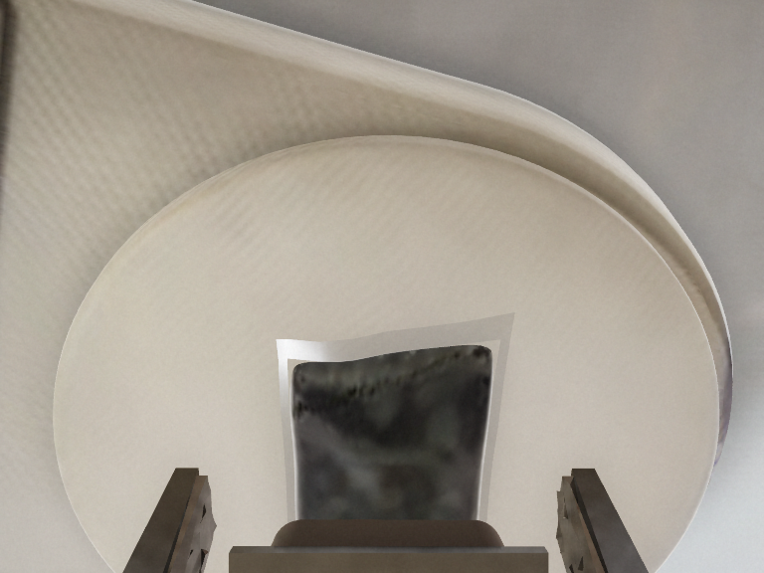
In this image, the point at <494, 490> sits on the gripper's right.
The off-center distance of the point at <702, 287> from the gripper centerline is 6.8cm to the right.
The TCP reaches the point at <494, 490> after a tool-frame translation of 2.4cm to the right, 1.0cm down and 1.9cm forward.
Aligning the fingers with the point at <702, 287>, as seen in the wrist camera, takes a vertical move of 3.3cm up.
